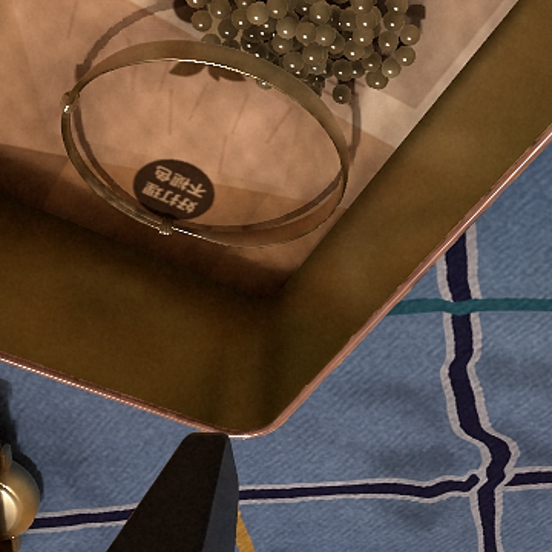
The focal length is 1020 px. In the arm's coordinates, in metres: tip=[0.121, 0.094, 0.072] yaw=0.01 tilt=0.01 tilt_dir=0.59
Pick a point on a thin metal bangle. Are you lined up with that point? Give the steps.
Thin metal bangle: at (319, 108)
Spot straight below the gripper: above the picture
Error right in the picture ≈ -0.020 m
Error up in the picture ≈ -0.037 m
Picture right, in the arm's axes = (cos(yaw), sin(yaw)) = (cos(0.01), sin(0.01)) = (1.000, 0.010)
Picture up, in the arm's axes = (-sin(yaw), cos(yaw)) = (-0.010, 1.000)
Move = error right × picture right + error up × picture up = -0.020 × (1.000, 0.010) + (-0.037) × (-0.010, 1.000) = (-0.020, -0.037) m
New position = tip + move = (0.121, 0.094) + (-0.020, -0.037) = (0.101, 0.057) m
Distance to move = √((-0.020)² + (-0.037)²) = 0.042 m
Lined up (within 0.02 m)? 0.042 ≥ 0.02, so no
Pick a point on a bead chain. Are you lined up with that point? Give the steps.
Bead chain: at (259, 26)
Spot straight below the gripper: above the picture
Error right in the picture ≈ -0.031 m
Error up in the picture ≈ -0.020 m
Picture right, in the arm's axes = (cos(yaw), sin(yaw)) = (cos(0.01), sin(0.01)) = (1.000, 0.010)
Picture up, in the arm's axes = (-sin(yaw), cos(yaw)) = (-0.010, 1.000)
Move = error right × picture right + error up × picture up = -0.031 × (1.000, 0.010) + (-0.020) × (-0.010, 1.000) = (-0.031, -0.020) m
New position = tip + move = (0.121, 0.094) + (-0.031, -0.020) = (0.090, 0.074) m
Distance to move = √((-0.031)² + (-0.020)²) = 0.037 m
Lined up (within 0.02 m)? 0.037 ≥ 0.02, so no
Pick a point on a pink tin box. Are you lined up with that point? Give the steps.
Pink tin box: at (157, 348)
Spot straight below the gripper: above the picture
Error right in the picture ≈ -0.063 m
Error up in the picture ≈ -0.097 m
Picture right, in the arm's axes = (cos(yaw), sin(yaw)) = (cos(0.01), sin(0.01)) = (1.000, 0.010)
Picture up, in the arm's axes = (-sin(yaw), cos(yaw)) = (-0.010, 1.000)
Move = error right × picture right + error up × picture up = -0.063 × (1.000, 0.010) + (-0.097) × (-0.010, 1.000) = (-0.062, -0.098) m
New position = tip + move = (0.121, 0.094) + (-0.062, -0.098) = (0.059, -0.004) m
Distance to move = √((-0.062)² + (-0.098)²) = 0.116 m
Lined up (within 0.02 m)? 0.116 ≥ 0.02, so no
